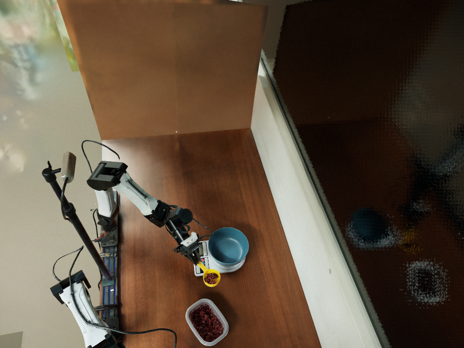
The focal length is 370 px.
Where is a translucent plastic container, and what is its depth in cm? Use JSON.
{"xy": [214, 306], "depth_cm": 140.3}
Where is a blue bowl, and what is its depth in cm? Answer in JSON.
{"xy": [236, 242], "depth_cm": 161.2}
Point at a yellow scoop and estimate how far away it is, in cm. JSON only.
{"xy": [206, 272], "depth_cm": 142.0}
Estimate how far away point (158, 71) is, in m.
1.735
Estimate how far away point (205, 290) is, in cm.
151.5
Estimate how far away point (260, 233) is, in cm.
169.8
